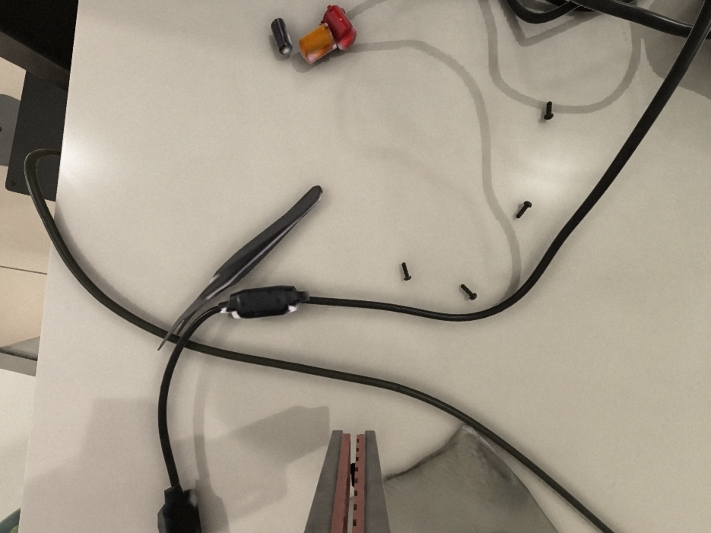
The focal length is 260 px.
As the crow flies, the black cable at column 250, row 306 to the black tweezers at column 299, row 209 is 2 in.
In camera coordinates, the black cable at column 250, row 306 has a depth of 5 in.
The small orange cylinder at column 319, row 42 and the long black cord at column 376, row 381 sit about 6 in from each other.
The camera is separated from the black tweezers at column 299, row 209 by 5 in.
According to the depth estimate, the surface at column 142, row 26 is 5 in from the camera.
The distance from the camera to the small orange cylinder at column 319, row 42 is 4 in.
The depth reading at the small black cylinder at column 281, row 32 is 5 in.
